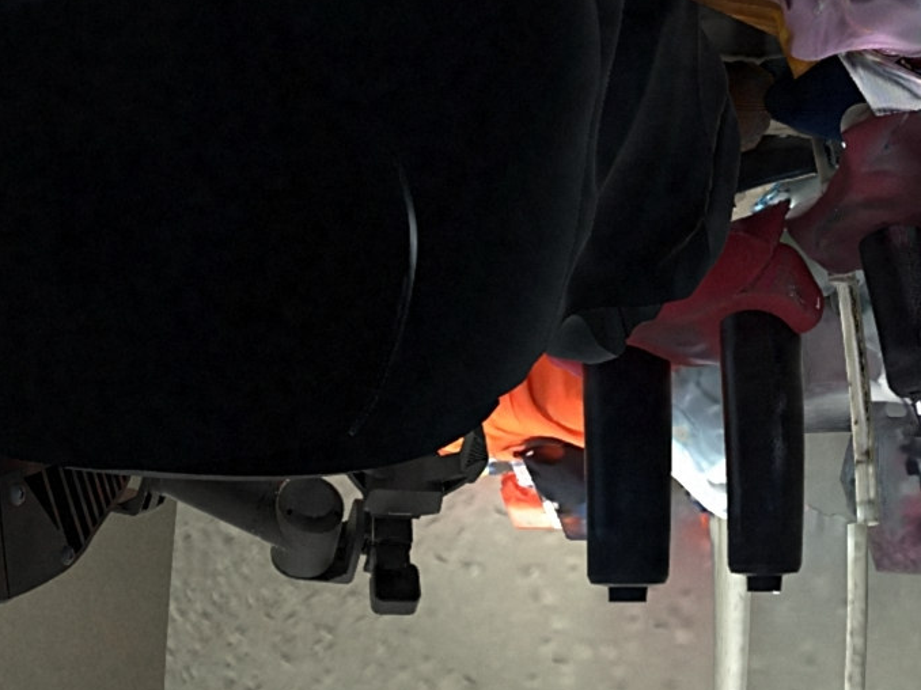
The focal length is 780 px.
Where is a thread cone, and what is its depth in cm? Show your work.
Location: (641, 474)
Opposite edges: (584, 474), (672, 474)
Span in the image = 672 - 584 = 88 px
Real span ~ 7.7 cm
Depth = focal length * real span / span in the image = 780 * 7.7 / 88 = 68.2 cm
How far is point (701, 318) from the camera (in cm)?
58.9
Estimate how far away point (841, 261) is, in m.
0.508
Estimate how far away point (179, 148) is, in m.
0.109
